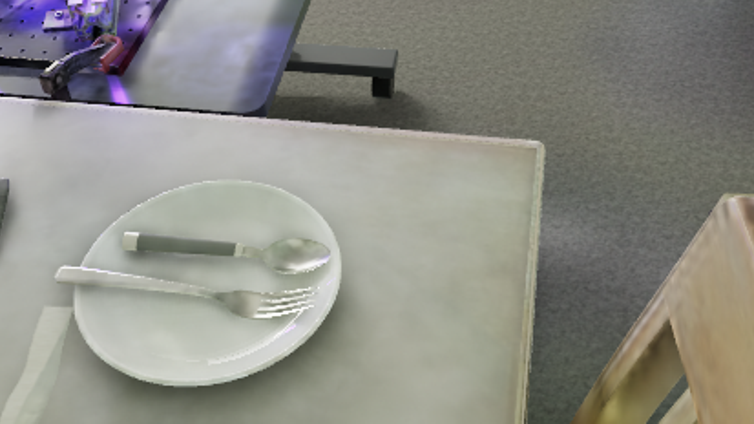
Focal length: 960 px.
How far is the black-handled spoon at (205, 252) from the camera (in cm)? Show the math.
Actual size: about 16.2 cm
Endpoints: (122, 250), (330, 257)
Size in pixels = sqrt((330 - 122)^2 + (257 - 250)^2) = 208 px
Distance = focal length * actual size / size in pixels = 960 * 16.2 / 208 = 74.8 cm
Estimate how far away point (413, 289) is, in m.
0.723
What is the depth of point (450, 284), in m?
0.725
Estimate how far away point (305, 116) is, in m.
2.067
